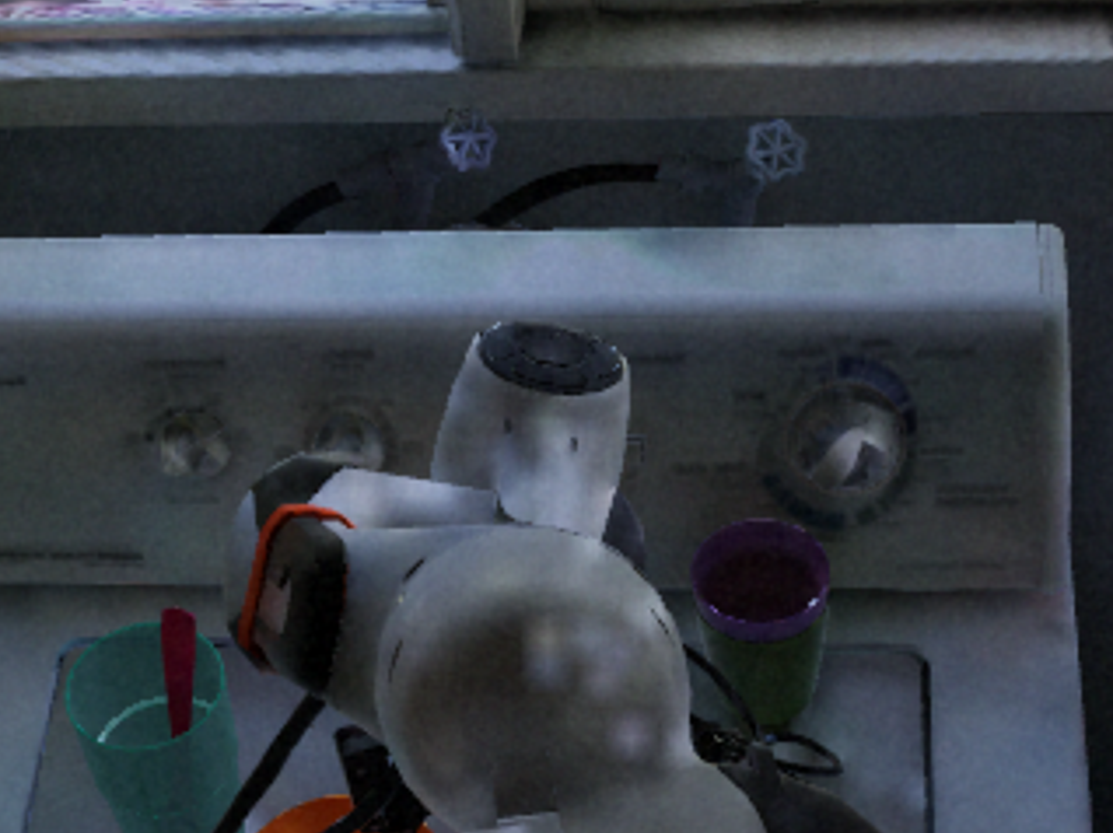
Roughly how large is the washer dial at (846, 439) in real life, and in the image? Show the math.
Physical size ≈ 6.1 cm
Opposite edges: (787, 439), (898, 439)
Size in pixels = 898 − 787 = 111 px
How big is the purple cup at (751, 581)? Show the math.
Physical size ≈ 7.6 cm
Opposite edges: (689, 581), (828, 581)
Size in pixels = 828 − 689 = 139 px
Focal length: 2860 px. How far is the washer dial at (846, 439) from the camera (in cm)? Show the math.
Depth = focal length × physical size / size in pixels = 2860 × 6.1 / 111 = 157.2 cm
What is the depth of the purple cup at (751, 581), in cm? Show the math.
Depth = focal length × physical size / size in pixels = 2860 × 7.6 / 139 = 156.4 cm
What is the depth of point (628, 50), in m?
1.781
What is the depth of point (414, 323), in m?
1.638
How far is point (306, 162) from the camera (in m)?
1.867
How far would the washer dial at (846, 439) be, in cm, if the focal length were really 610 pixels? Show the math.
Depth = focal length × physical size / size in pixels = 610 × 6.1 / 111 = 33.5 cm
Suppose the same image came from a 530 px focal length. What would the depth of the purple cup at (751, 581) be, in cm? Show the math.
Depth = focal length × physical size / size in pixels = 530 × 7.6 / 139 = 29.0 cm
